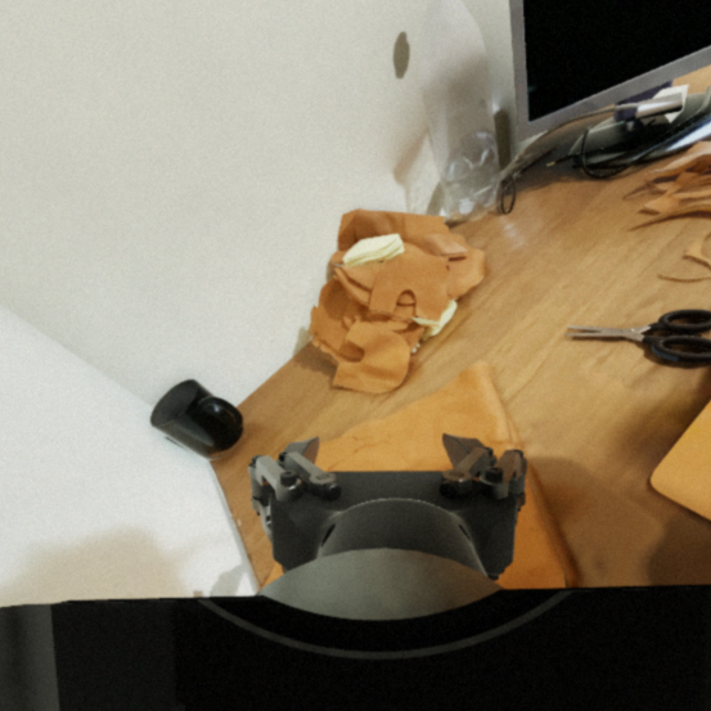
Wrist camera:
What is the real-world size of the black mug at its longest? About 13.0 cm
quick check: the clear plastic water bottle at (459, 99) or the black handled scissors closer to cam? The black handled scissors
